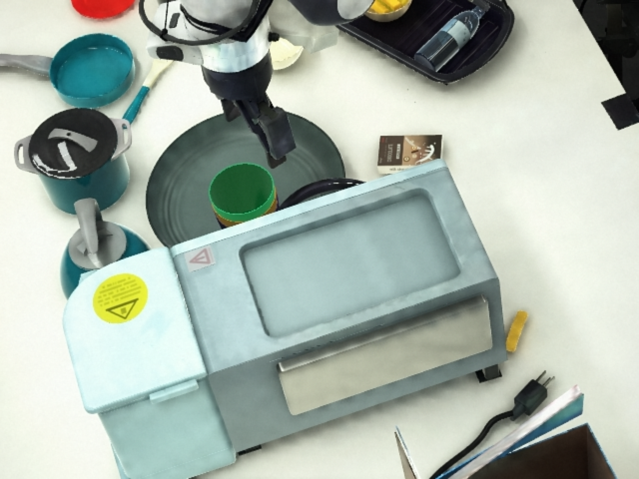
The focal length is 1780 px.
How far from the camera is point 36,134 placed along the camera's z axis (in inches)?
87.77

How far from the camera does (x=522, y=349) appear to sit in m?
2.051

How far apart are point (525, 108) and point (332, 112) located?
0.247 metres

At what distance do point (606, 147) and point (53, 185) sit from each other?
0.686 meters

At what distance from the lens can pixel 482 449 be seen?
1.984 meters

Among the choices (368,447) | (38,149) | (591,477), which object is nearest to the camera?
(591,477)

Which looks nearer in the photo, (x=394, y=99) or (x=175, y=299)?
(x=175, y=299)

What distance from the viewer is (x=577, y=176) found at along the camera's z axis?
2182 mm

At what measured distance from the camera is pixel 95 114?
2.235 m

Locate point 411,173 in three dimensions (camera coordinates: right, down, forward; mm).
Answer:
(102, -73, 1963)

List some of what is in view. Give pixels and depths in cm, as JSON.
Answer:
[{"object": "teal kettle", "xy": [83, 207], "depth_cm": 210.2}, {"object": "light blue toaster oven", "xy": [156, 388], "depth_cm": 184.4}, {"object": "cookware", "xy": [82, 142], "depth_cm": 219.6}, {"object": "toy water bottle", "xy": [438, 51], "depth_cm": 228.2}, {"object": "teal frying pan", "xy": [94, 63], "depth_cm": 239.7}, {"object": "green cup", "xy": [245, 185], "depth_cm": 213.8}]

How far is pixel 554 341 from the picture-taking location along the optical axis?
2051 millimetres

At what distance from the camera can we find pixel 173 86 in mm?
2357

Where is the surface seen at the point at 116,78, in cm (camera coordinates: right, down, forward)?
(-27.1, -21.5, 237.6)

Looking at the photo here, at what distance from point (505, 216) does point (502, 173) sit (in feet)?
0.215

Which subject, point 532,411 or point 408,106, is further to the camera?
point 408,106

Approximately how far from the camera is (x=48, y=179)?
2194 mm

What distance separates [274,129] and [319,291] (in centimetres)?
18.4
